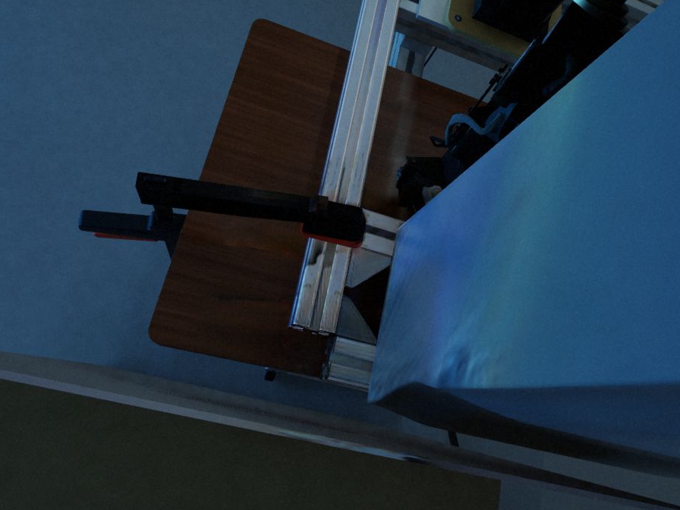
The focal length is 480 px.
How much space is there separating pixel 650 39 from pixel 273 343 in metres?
0.36

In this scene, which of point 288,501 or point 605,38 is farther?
point 288,501

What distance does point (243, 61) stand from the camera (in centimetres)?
51.6

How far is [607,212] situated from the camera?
18.4 cm

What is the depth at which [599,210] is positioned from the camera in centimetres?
18.9

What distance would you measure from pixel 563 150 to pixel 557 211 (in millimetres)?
31

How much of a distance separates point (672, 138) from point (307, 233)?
31.3 cm

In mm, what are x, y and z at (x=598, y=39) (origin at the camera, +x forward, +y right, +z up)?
(309, 169, 141)

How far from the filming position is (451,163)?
17.31 inches

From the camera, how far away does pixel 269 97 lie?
0.51m

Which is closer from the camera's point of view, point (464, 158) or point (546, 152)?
point (546, 152)

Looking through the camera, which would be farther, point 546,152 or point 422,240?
point 422,240

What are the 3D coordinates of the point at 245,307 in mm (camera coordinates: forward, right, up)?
(453, -89, -49)

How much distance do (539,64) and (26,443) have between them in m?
0.60

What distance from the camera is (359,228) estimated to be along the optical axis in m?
0.45

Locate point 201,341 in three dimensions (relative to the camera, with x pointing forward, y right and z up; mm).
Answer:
(436, -125, -78)

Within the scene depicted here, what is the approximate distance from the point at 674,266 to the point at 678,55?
0.261 feet

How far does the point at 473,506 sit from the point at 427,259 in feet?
1.37

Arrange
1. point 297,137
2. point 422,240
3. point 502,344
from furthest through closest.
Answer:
point 297,137, point 422,240, point 502,344

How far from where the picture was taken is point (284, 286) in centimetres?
46.7

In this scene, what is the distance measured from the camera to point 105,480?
0.52 meters

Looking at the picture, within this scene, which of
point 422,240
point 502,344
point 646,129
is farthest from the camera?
point 422,240

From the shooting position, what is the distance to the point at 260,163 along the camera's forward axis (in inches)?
19.38
